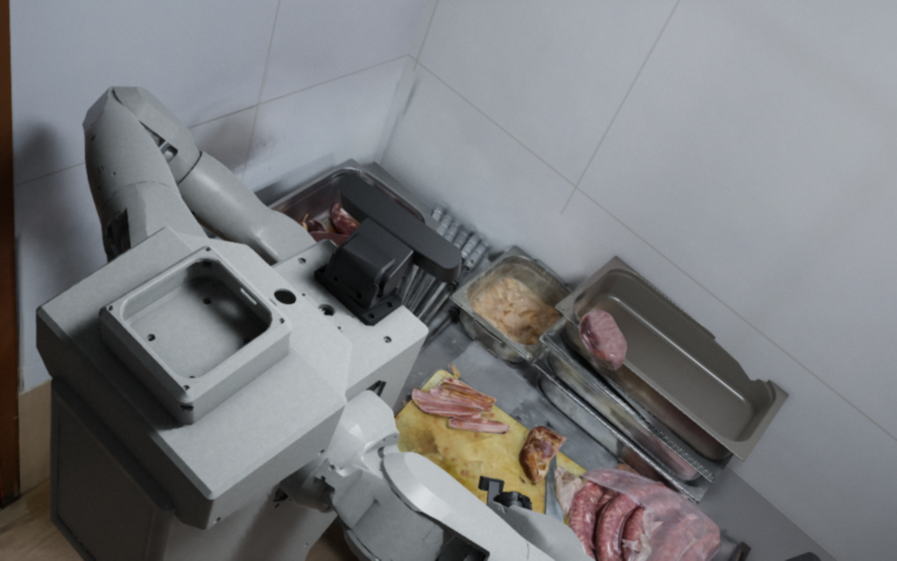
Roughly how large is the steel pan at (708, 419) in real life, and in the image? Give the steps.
Real span ≈ 53.9 cm
Edge pixels: (576, 288), (761, 437)
Span in the image = √((761 - 576)² + (437 - 288)²) = 238 px
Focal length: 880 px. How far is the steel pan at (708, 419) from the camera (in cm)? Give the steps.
Depth = focal length × real span / span in the image = 880 × 53.9 / 238 = 199.3 cm
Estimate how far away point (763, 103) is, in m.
1.877
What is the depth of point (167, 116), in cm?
143.1
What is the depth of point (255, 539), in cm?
107.9
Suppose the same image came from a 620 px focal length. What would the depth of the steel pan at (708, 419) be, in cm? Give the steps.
Depth = focal length × real span / span in the image = 620 × 53.9 / 238 = 140.4 cm
